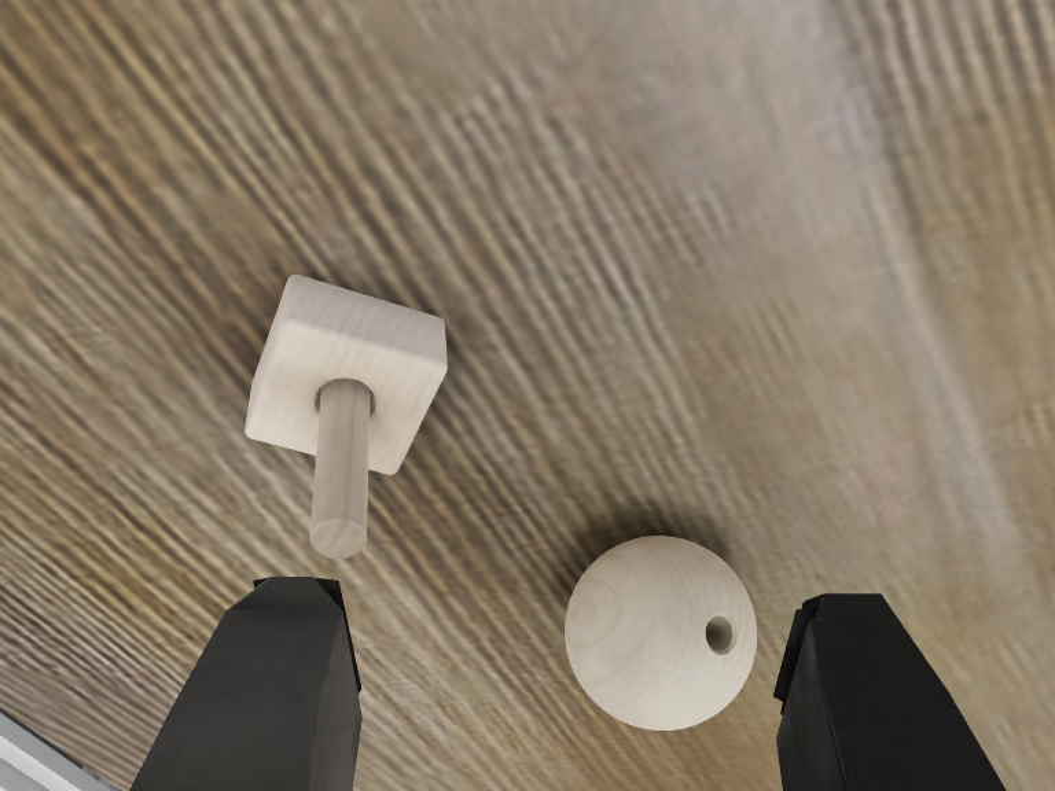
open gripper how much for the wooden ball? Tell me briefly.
Probably around 4.0 centimeters.
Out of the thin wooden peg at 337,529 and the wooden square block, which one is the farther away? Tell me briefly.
The wooden square block, I'd say.
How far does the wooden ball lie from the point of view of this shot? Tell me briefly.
Somewhere near 22.7 centimeters.
